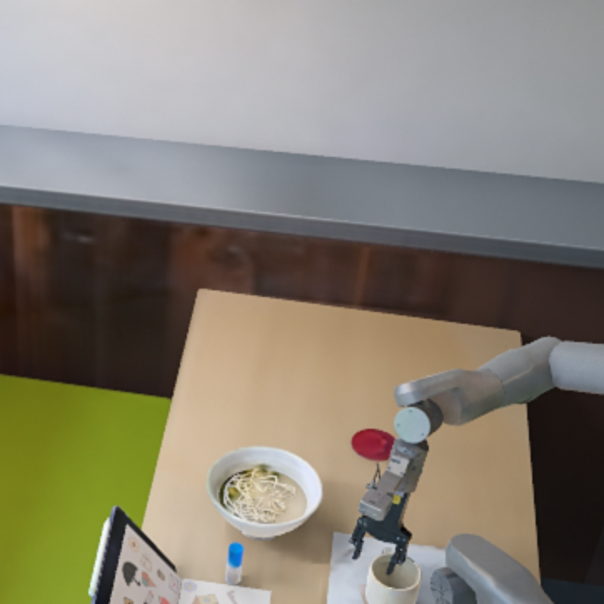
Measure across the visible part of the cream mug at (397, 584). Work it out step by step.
Physical size ~ 8.6 cm
Opposite edges: (367, 576), (418, 591)
Size in the image = sqrt((418 - 367)**2 + (591 - 576)**2) = 53 px
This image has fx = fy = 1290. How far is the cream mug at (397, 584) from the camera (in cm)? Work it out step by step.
Depth = focal length * physical size / size in the image = 1290 * 8.6 / 53 = 209.3 cm
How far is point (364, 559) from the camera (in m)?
2.293
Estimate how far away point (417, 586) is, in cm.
214.4
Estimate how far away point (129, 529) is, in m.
2.191
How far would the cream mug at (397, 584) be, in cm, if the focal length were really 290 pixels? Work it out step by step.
Depth = focal length * physical size / size in the image = 290 * 8.6 / 53 = 47.1 cm
